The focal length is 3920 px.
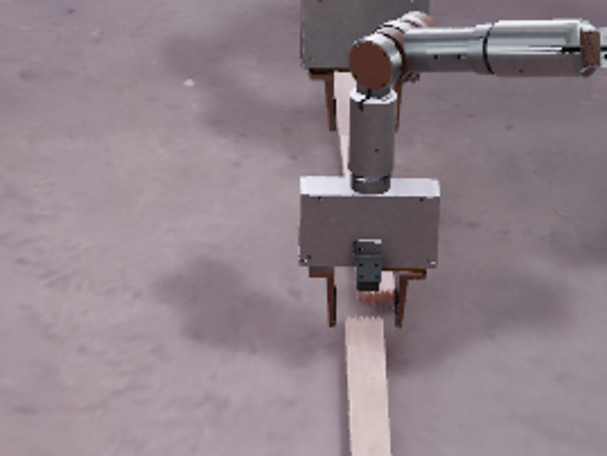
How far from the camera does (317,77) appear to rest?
14.609 feet

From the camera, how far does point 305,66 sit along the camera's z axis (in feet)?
14.587

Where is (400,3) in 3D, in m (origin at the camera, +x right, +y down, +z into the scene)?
(0.110, -0.255, 4.441)

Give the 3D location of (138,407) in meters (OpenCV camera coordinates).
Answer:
(-0.171, 0.186, 4.065)

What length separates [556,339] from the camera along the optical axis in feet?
13.791

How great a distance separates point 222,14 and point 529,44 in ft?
3.196

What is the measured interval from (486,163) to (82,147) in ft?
1.532

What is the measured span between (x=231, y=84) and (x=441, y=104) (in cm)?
25.2

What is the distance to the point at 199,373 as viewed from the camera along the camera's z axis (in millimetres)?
4123

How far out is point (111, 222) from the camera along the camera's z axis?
4382 mm

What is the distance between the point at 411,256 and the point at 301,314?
20.4cm

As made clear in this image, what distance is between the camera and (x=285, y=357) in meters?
4.155

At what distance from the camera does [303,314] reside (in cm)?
422.9

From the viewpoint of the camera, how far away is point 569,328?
422.4 centimetres

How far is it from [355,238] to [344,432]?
202 mm

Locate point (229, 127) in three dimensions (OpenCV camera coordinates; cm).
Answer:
(-8.7, -11.7, 457.6)

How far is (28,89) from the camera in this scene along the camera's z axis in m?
4.639
